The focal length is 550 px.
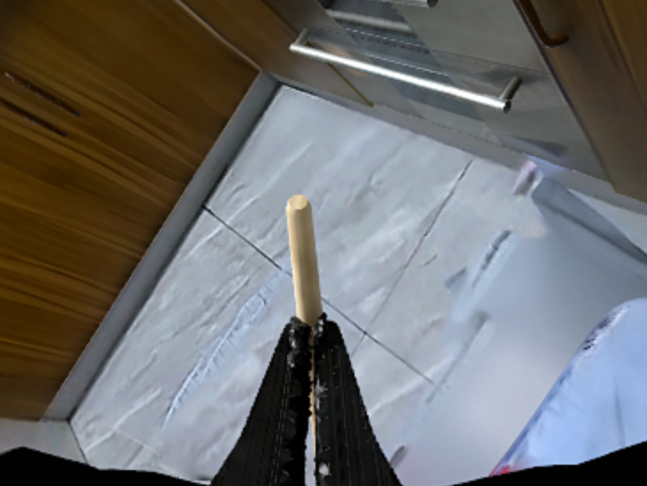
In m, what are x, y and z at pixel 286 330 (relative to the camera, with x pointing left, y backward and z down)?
(0.007, -0.112, 0.018)

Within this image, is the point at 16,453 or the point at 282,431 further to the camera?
the point at 282,431

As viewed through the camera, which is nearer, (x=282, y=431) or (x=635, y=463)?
(x=635, y=463)

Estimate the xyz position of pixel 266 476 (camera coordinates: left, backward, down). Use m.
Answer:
(0.008, -0.080, 0.033)

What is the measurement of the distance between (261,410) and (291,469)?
11 millimetres

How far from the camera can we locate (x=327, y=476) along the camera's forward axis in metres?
0.081

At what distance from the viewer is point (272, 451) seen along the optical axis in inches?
3.32

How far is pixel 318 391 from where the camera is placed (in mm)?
99

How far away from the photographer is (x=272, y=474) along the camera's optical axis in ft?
0.264

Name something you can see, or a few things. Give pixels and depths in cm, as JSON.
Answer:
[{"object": "beige chopstick", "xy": [298, 243], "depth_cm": 9.0}]

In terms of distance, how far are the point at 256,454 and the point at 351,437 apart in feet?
0.048

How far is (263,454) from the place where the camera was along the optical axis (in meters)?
0.084

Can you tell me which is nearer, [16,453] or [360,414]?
[16,453]

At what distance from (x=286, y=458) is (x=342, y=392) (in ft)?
0.053

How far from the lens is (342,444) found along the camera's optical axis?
0.085 metres

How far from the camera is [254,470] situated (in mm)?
81

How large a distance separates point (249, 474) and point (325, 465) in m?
0.011

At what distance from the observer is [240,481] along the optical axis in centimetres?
7.9
